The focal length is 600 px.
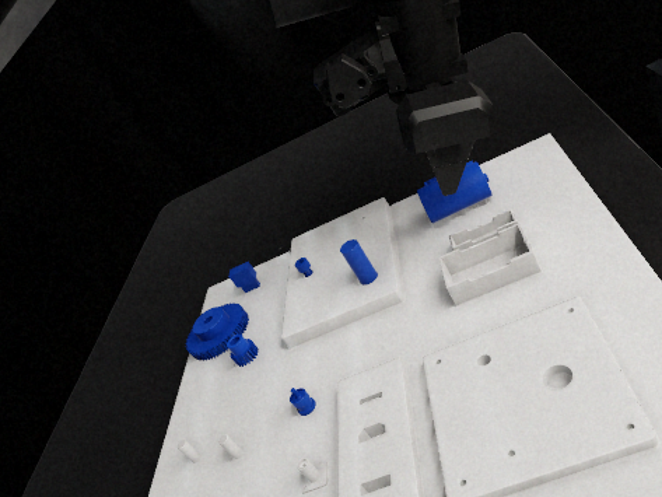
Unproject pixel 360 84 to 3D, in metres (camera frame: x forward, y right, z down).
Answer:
(0.440, 0.022, -0.121)

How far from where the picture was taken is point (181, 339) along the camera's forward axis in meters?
0.608

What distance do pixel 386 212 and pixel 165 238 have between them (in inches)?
15.71

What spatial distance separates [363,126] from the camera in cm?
80.3

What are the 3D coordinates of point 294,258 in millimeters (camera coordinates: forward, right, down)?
(577, -35, 9)

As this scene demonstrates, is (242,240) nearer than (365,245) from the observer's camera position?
No

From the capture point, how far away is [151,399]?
552mm

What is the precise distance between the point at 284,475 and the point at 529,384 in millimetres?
170

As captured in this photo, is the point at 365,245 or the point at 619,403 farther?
the point at 365,245

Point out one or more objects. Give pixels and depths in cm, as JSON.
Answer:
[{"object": "large blue gear", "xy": [227, 325], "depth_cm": 55.1}, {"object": "blue peg", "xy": [349, 251], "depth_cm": 46.7}]

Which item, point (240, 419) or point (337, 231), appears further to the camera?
point (337, 231)

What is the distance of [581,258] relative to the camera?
40.4cm

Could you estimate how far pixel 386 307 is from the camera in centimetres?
46.8

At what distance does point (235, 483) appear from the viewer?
409 millimetres

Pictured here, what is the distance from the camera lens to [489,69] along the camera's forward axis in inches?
29.27

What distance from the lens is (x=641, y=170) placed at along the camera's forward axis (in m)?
0.452

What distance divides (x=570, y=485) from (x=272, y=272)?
14.81 inches

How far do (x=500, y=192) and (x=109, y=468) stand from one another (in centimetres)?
40.3
